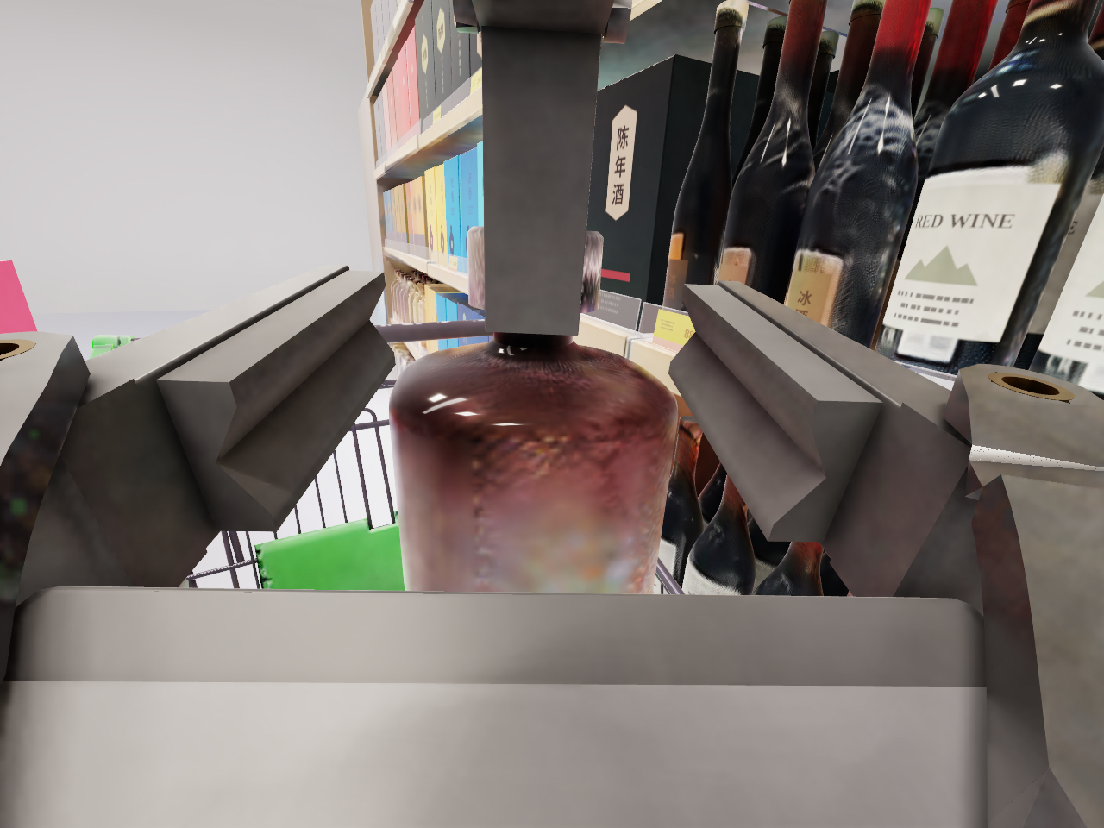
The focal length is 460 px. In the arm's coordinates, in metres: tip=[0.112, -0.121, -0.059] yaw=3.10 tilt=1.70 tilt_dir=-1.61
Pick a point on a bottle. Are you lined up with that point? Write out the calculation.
Bottle: pixel (861, 211)
Spot straight below the gripper: (533, 392)
Error right in the picture ≈ 0.234 m
Error up in the picture ≈ 0.250 m
Picture right, in the arm's axes = (cos(yaw), sin(yaw)) = (cos(3.10), sin(3.10)) = (-0.999, 0.042)
Picture up, in the arm's axes = (-sin(yaw), cos(yaw)) = (-0.042, -0.999)
Move = error right × picture right + error up × picture up = 0.234 × (-0.999, 0.042) + 0.250 × (-0.042, -0.999) = (-0.244, -0.240) m
Goal = tip + move = (0.112, -0.121) + (-0.244, -0.240) = (-0.132, -0.361) m
Distance to move = √((-0.244)² + (-0.240)²) = 0.342 m
Lined up (within 0.02 m)? 0.342 ≥ 0.02, so no
